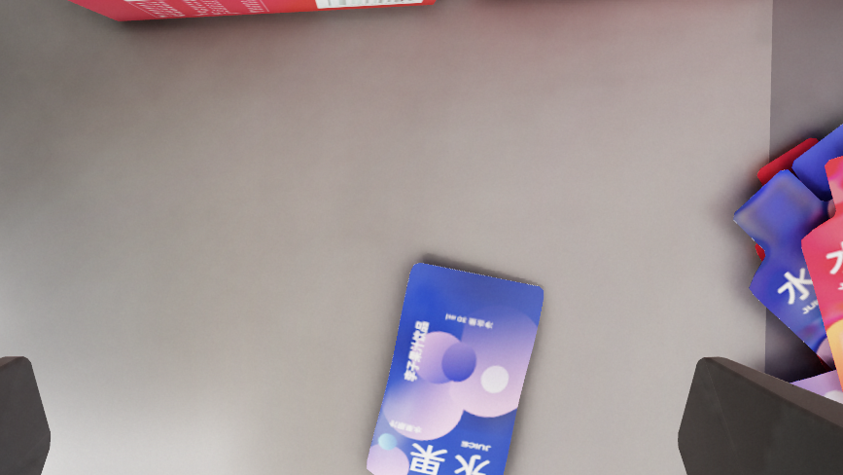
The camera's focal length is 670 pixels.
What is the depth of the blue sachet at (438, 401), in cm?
32.7
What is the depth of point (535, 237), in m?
0.32
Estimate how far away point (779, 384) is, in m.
0.07
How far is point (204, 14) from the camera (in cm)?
29.7
